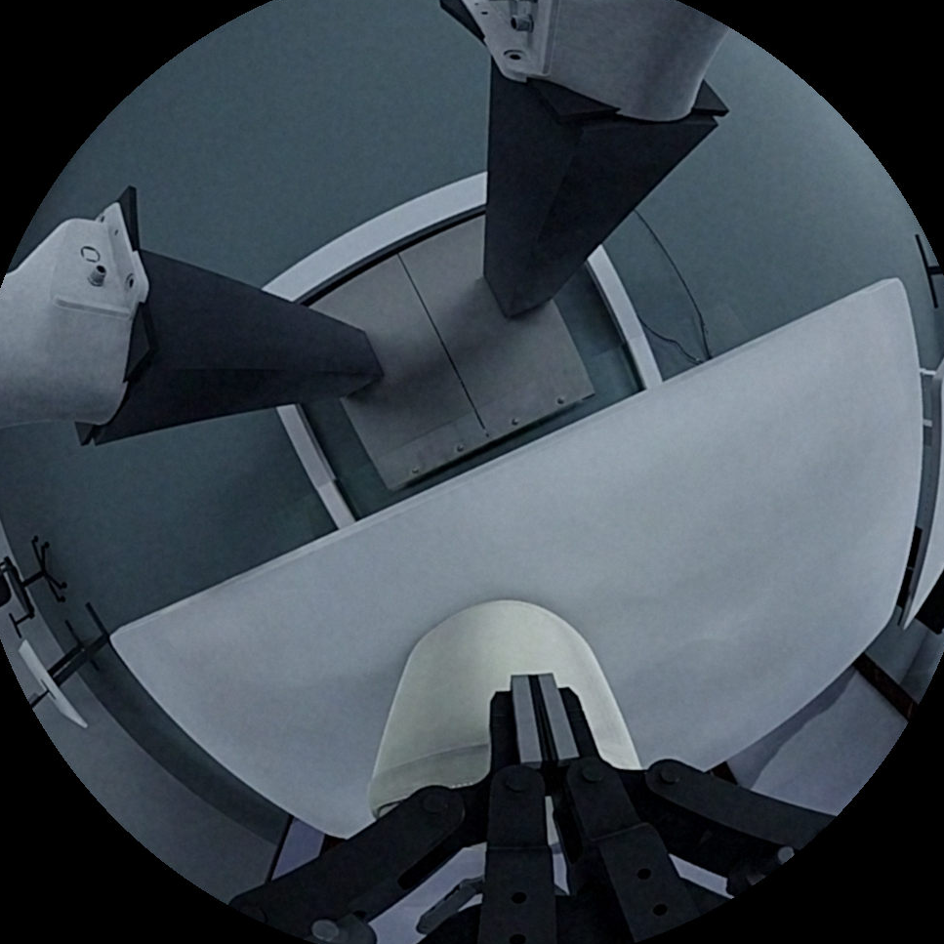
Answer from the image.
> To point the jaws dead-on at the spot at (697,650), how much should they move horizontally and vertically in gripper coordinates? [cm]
18.0 centimeters right / 10.8 centimeters down.
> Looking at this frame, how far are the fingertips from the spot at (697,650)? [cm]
24.5 centimeters.
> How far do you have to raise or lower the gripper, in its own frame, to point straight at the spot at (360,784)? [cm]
35.9 centimeters down.
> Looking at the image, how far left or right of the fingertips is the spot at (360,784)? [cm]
16.4 centimeters left.
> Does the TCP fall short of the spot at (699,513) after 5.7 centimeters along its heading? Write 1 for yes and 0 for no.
1
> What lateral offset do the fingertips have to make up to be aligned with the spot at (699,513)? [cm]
13.6 centimeters right.
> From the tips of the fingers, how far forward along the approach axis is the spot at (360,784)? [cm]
15.2 centimeters.
